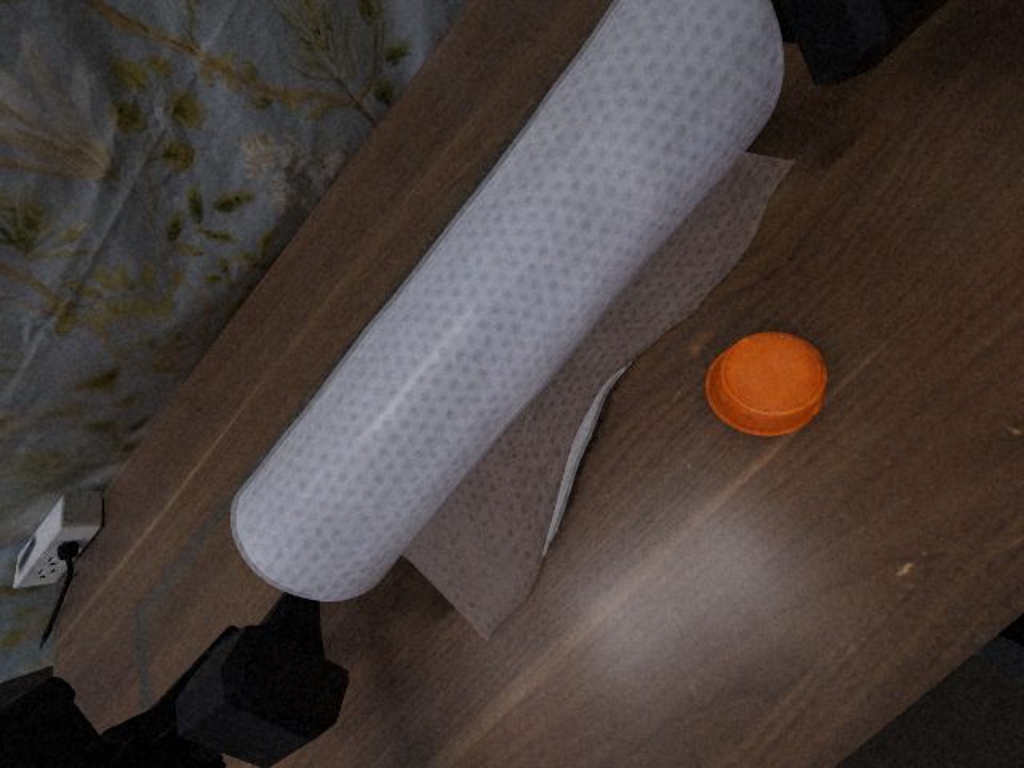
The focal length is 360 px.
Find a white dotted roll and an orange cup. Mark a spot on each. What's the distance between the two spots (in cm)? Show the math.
White dotted roll: at (591, 183), depth ≈ 18.9 cm
Orange cup: at (770, 402), depth ≈ 19.4 cm
Offset across the image ≈ 15.3 cm
Depth offset = 19.4 - 18.9 = 0.5 cm
Total distance = √(offset across the image² + depth offset²) = √(15.3² + 0.5²) = 15.3 cm
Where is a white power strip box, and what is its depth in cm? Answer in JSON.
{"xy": [74, 536], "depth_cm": 54.5}
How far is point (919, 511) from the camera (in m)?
0.181
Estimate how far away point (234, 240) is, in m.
0.488
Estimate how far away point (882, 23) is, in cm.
13.1
